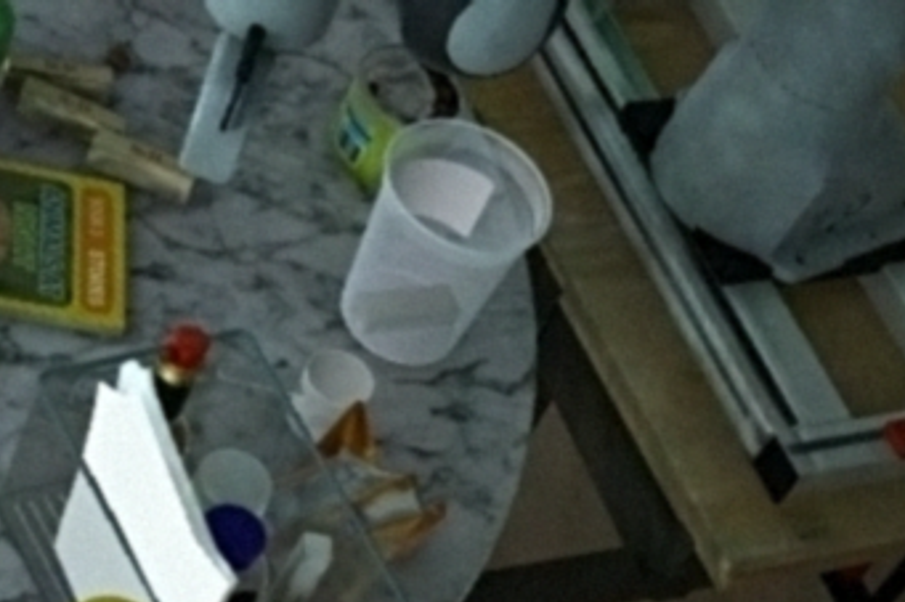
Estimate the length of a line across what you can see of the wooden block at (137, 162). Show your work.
True size ≈ 7.4 cm
Edges: (90, 144), (192, 185)
Size in pixels = √((192 − 90)² + (185 − 144)²) = 110 px
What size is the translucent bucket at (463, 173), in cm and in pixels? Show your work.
True size ≈ 16.4 cm
Edges: (351, 331), (506, 139)
Size in pixels = √((506 − 351)² + (331 − 139)²) = 247 px
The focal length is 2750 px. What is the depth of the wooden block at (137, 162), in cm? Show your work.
Depth = focal length × true size / size in pixels = 2750 × 7.4 / 110 = 185.0 cm
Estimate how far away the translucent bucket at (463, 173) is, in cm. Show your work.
Depth = focal length × true size / size in pixels = 2750 × 16.4 / 247 = 182.6 cm
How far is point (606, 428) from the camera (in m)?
2.011
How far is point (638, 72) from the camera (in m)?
2.118
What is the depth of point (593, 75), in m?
2.085
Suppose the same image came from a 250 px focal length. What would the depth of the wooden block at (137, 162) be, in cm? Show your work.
Depth = focal length × true size / size in pixels = 250 × 7.4 / 110 = 16.8 cm
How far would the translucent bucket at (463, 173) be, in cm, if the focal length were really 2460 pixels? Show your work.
Depth = focal length × true size / size in pixels = 2460 × 16.4 / 247 = 163.3 cm
